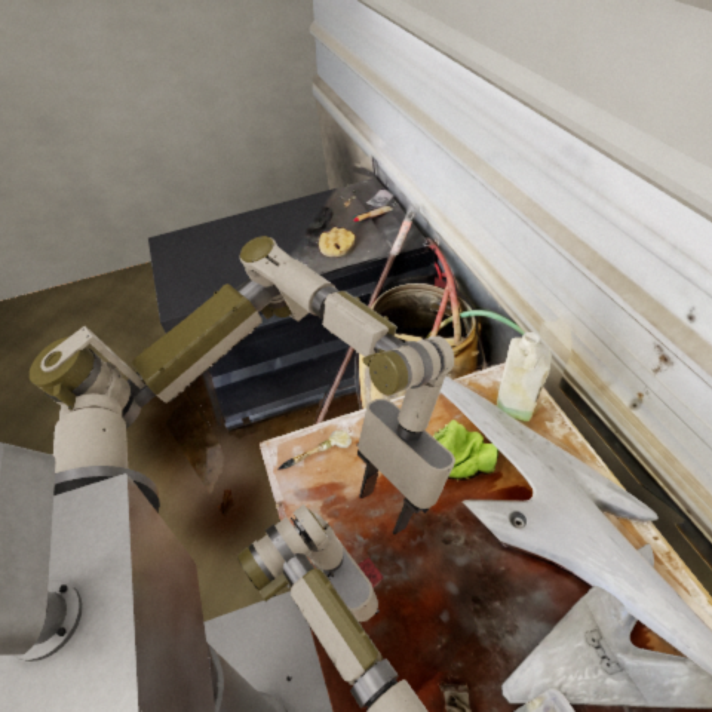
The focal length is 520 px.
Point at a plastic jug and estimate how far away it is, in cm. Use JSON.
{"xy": [515, 396], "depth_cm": 118.5}
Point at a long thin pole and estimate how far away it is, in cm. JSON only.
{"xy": [405, 223], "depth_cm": 180.9}
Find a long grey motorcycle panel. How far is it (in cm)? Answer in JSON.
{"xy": [571, 491], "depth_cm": 104.2}
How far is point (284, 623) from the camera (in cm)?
132.7
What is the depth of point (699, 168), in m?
0.846
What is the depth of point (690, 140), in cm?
85.0
